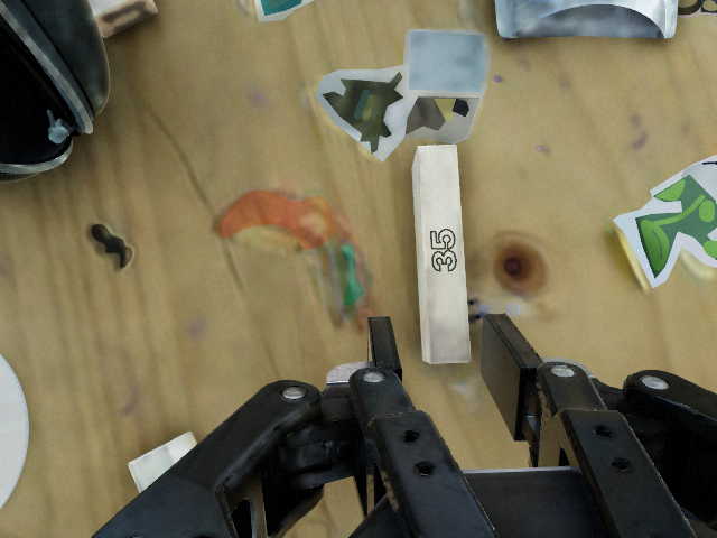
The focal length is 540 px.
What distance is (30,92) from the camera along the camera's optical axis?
20.8 centimetres

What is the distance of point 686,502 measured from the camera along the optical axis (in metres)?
0.12

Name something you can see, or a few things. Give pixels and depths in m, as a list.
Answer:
- wooden block (443,242): 0.182 m

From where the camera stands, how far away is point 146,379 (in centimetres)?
20.2

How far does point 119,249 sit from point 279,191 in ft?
0.22

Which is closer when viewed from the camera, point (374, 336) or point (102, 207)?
point (374, 336)

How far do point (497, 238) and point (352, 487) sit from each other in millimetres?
108

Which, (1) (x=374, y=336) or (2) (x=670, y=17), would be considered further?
(2) (x=670, y=17)

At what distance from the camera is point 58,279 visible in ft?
0.68

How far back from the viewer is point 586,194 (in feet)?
0.69

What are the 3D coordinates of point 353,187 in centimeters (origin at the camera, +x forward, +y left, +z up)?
(21.1, 0.2, 3.2)

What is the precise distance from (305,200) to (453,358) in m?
0.08

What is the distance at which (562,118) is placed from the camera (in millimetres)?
213

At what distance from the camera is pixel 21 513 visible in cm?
19.7

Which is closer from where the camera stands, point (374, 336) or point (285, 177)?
point (374, 336)

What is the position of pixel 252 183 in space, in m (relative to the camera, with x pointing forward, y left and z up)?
(0.212, 0.042, 0.034)

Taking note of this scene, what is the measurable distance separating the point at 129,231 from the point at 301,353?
0.08 metres

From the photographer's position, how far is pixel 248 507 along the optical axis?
99 mm
